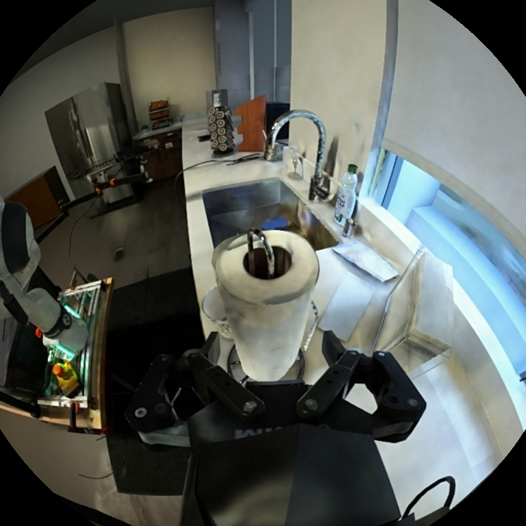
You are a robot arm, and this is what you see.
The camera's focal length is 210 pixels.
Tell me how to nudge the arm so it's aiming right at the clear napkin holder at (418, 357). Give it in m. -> 0.262 m to the right and 0.114 m down
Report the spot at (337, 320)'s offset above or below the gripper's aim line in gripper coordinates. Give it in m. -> 0.125 m down
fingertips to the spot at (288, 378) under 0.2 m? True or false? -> false
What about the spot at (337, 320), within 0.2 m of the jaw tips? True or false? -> false
